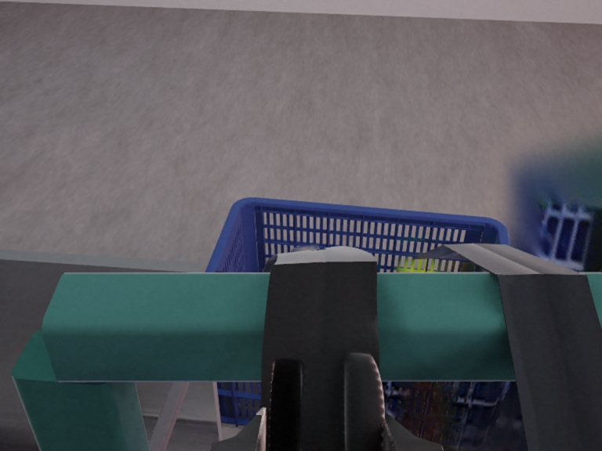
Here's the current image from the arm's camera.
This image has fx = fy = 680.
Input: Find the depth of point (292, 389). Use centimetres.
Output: 20.6 cm
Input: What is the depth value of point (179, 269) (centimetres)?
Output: 69.0 cm
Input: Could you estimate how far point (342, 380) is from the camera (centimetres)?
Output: 19.3 cm
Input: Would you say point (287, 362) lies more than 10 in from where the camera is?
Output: no
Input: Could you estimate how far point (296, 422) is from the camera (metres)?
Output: 0.204 m
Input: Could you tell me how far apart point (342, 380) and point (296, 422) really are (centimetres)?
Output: 2.3 cm
